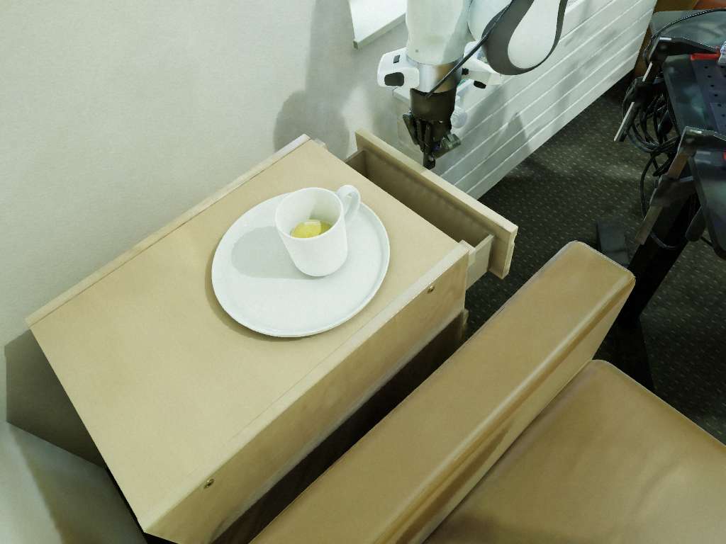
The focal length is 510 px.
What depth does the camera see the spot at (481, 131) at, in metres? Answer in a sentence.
The range from the camera to the spot at (481, 131) is 1.318 m.
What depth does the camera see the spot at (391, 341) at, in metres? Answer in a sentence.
The range from the camera to the spot at (391, 341) is 0.738 m.
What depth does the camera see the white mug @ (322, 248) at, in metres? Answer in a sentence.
The range from the camera to the white mug @ (322, 248) is 0.671 m.
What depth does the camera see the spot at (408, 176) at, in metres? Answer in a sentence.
The range from the camera to the spot at (408, 176) is 0.959 m.
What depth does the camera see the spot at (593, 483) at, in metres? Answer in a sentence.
The range from the camera to the spot at (593, 483) is 0.790 m.
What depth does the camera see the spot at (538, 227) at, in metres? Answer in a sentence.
The range from the camera to the spot at (538, 227) is 1.649 m.
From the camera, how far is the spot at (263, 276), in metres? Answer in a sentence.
By my estimate, the spot at (263, 276) is 0.750 m from the camera.
